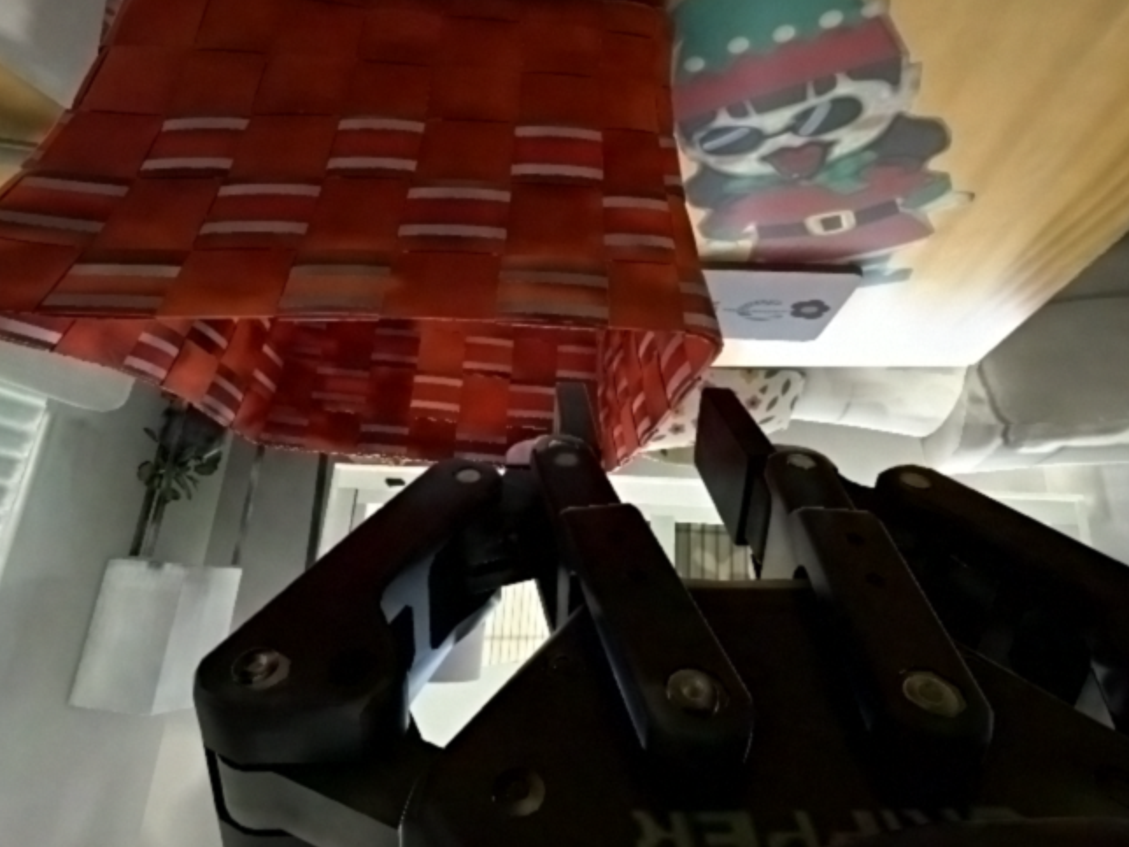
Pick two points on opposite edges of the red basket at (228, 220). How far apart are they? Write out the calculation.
Physical span ≈ 12.0 cm
Edges: (7, 181), (695, 244)
Span in the image = √((695 - 7)² + (244 - 181)²) = 691 px
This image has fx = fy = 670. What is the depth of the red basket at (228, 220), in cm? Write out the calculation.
Depth = focal length · physical span / span in the image = 670 · 12.0 / 691 = 11.6 cm
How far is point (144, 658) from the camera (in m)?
1.512
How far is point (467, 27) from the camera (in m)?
0.142
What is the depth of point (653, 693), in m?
0.069
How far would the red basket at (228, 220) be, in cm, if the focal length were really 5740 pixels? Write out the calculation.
Depth = focal length · physical span / span in the image = 5740 · 12.0 / 691 = 99.7 cm
